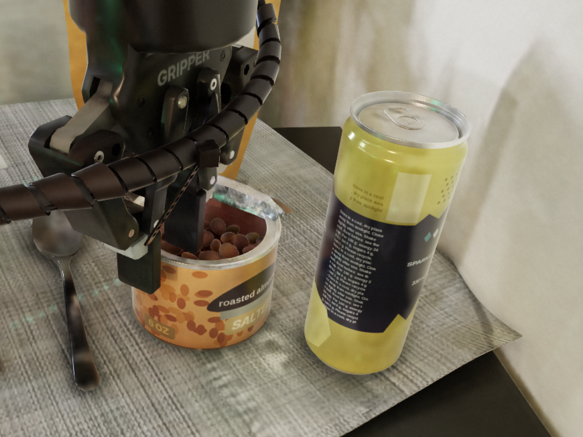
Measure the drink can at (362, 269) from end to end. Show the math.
Actual size ≈ 14.9 cm
Endpoints: (330, 367), (420, 94)
Apparent size = sqrt((420 - 330)^2 + (367 - 94)^2) = 287 px
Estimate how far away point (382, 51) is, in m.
0.54
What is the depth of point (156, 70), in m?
0.25
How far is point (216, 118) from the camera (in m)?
0.24
